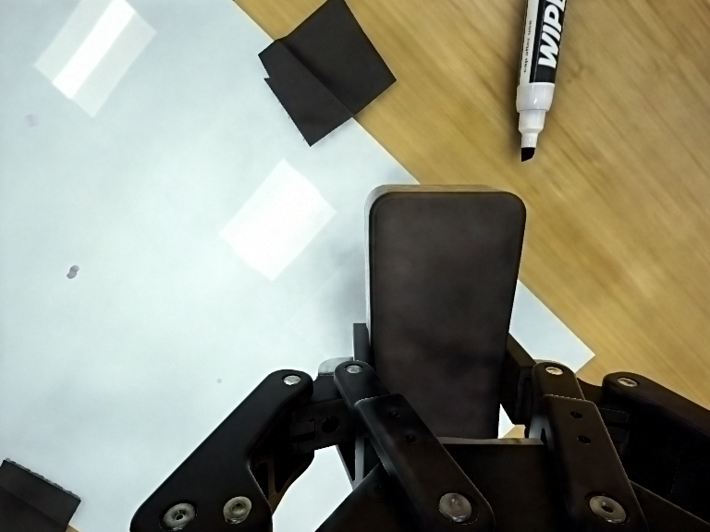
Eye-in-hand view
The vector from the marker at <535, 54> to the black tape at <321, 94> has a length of 10.1 cm.
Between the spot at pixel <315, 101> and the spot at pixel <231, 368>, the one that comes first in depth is the spot at pixel <315, 101>.
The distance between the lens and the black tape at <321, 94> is 19.7 cm.
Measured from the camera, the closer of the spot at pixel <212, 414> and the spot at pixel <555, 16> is the spot at pixel <555, 16>.
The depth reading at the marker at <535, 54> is 18.5 cm.
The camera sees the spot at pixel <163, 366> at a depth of 23.0 cm.
